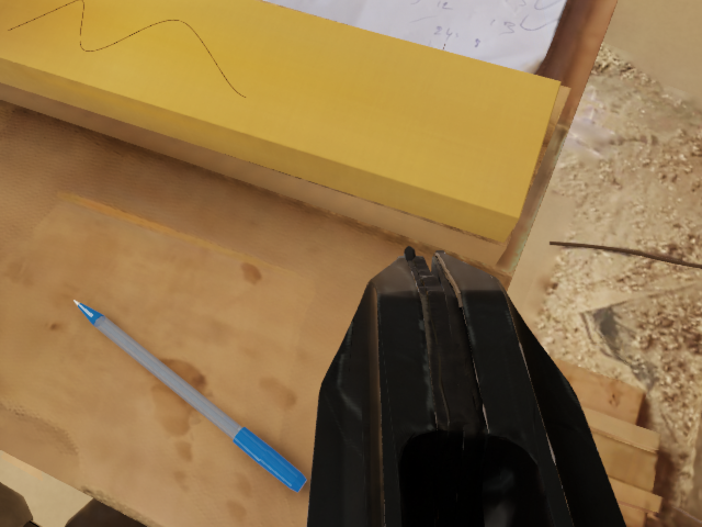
Input: Estimate the distance between the camera and the yellow wooden plank @ (441, 137). Use inches.
Output: 9
Input: Which of these is closer to the viewer: the spot at (434, 21) or the spot at (385, 38)?
Output: spot at (385, 38)
Input: Along the viewing direction, how far away is the pen @ (127, 346) in inches?
Output: 10
Input: Find the distance between the spot at (161, 22) and the camera. Use inches.
Output: 10
Input: Distance of the pen @ (127, 346) relative to the yellow wooden plank @ (441, 137) in inches?
Output: 7
Input: How far away does the spot at (491, 240) sit from the point where this was shot in inches?
Output: 10
